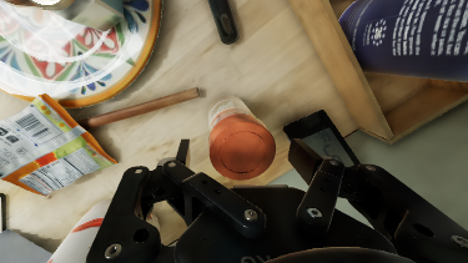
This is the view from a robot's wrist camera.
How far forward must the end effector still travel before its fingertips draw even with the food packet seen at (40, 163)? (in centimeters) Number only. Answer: 7.1
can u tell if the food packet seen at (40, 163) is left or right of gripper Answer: left
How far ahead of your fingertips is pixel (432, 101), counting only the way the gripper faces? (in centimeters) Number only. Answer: 6.0
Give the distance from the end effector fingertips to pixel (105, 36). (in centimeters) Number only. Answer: 20.0
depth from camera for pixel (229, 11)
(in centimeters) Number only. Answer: 21.5
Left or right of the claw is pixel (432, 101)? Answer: right
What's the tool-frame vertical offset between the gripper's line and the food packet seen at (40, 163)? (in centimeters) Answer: down by 6.4
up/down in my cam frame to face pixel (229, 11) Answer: up
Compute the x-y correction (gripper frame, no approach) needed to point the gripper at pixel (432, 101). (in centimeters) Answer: right by 25.0 / up by 2.2
